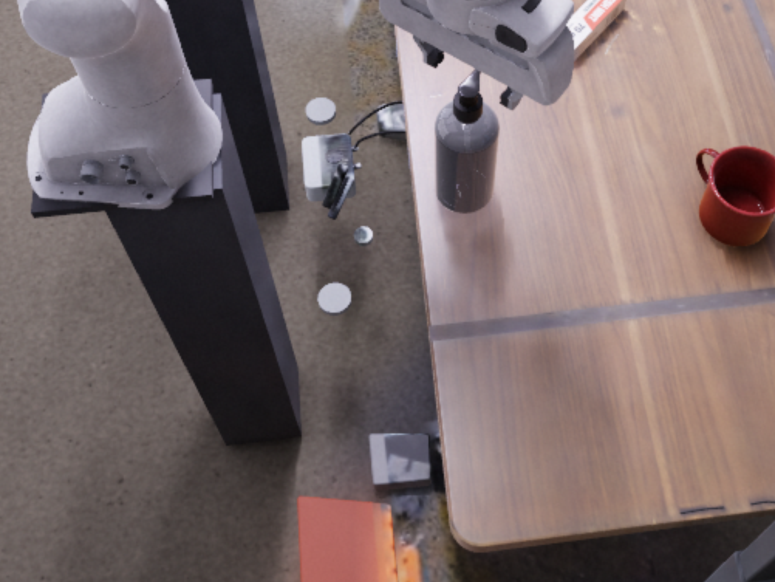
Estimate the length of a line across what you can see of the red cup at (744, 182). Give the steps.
True size ≈ 11.4 cm
Opposite edges: (742, 145), (748, 245)
Size in pixels = √((748 − 742)² + (245 − 145)²) = 100 px
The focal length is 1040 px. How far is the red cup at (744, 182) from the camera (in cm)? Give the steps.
Distance = focal length × true size ÷ size in pixels = 1040 × 11.4 ÷ 100 = 118.6 cm
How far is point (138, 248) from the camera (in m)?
1.31
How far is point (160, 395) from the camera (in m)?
1.99
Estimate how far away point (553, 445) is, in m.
1.06
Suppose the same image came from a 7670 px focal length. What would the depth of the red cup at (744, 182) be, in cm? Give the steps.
Distance = focal length × true size ÷ size in pixels = 7670 × 11.4 ÷ 100 = 874.4 cm
